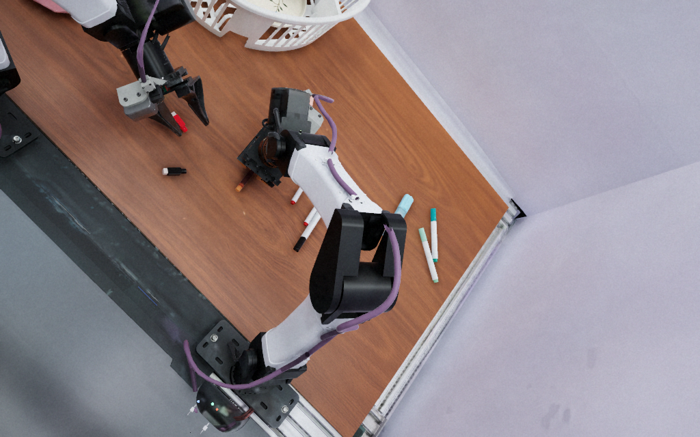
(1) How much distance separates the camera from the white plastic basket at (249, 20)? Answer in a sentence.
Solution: The scene depth at the white plastic basket at (249, 20) is 1.0 metres.
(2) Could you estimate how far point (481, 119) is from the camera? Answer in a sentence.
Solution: In camera coordinates, point (481, 119) has a depth of 1.4 metres.
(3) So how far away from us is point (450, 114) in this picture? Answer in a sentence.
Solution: Looking through the camera, point (450, 114) is about 1.4 metres away.
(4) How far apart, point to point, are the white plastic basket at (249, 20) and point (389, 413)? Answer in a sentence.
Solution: As the crow flies, the white plastic basket at (249, 20) to point (389, 413) is 0.8 metres.
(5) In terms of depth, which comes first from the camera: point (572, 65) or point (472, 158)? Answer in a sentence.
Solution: Between point (472, 158) and point (572, 65), the nearer to the camera turns out to be point (572, 65).
